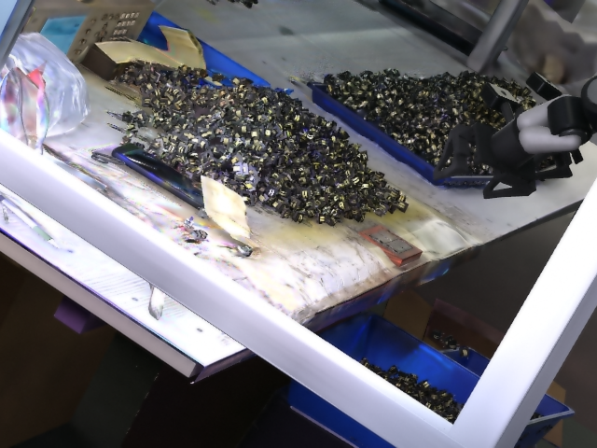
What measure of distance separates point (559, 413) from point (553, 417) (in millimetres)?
48

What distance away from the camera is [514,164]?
297.6cm

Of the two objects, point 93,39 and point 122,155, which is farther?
point 93,39

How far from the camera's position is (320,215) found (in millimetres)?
3073

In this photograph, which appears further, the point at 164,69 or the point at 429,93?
the point at 429,93

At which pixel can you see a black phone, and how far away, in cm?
(179, 189), 287.0 cm

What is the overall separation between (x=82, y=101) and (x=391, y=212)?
59.3 cm

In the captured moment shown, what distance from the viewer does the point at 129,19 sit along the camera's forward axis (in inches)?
128.66

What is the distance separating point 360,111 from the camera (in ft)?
12.411

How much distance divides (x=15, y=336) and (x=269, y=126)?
610 millimetres

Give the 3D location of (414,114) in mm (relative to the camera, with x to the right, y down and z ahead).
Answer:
(201, -190, 3763)

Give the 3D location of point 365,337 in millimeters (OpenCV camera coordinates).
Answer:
(104, 176, 3384)

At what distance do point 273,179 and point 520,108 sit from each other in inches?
19.87

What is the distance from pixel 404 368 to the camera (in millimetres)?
3380

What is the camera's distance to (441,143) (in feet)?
12.198

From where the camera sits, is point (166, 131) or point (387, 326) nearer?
point (166, 131)

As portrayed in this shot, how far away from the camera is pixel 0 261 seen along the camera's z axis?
3.332 m

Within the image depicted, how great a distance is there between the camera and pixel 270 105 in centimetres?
324.1
